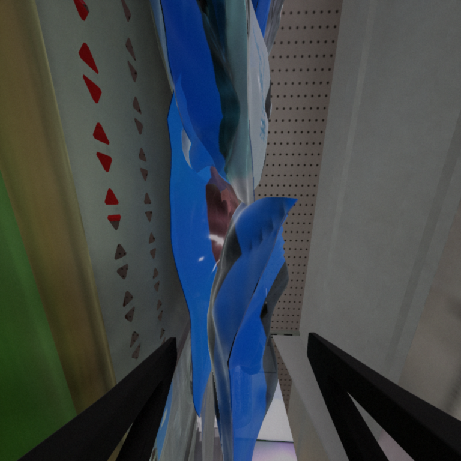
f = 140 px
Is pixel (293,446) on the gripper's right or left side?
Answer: right
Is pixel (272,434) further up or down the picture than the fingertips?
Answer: down
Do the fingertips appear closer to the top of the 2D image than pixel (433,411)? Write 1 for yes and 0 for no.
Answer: 1
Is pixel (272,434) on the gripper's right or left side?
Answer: right
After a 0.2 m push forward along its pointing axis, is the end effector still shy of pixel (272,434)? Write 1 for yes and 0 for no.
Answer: 0
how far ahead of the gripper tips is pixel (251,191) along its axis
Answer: around 0.017 m
